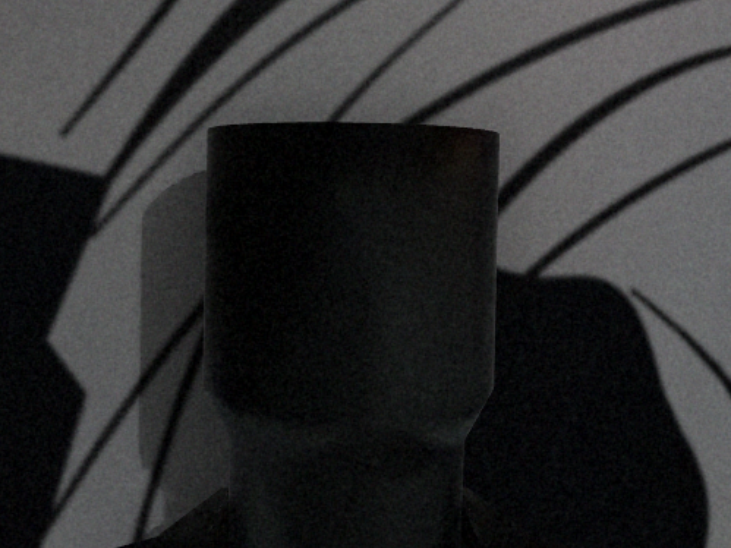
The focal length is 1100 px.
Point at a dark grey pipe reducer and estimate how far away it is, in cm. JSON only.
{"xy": [371, 498], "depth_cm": 14.7}
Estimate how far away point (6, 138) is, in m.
0.179
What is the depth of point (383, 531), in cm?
14.8
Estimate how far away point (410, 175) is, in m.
0.143
